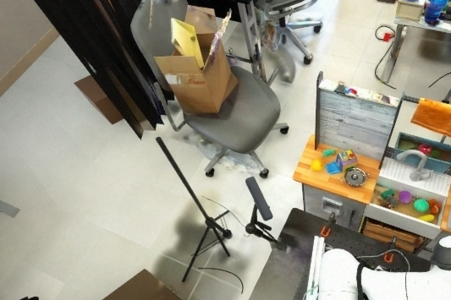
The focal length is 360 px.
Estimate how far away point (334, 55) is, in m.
2.986
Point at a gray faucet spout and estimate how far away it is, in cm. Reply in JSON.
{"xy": [404, 154], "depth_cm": 160.6}
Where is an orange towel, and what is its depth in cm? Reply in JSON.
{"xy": [440, 122], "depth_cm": 138.2}
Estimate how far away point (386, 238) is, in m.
2.036
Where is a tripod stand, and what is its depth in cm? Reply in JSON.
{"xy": [228, 233], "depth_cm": 223.0}
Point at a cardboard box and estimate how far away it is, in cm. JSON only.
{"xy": [199, 77], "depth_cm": 192.3}
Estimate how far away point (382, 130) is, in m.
1.596
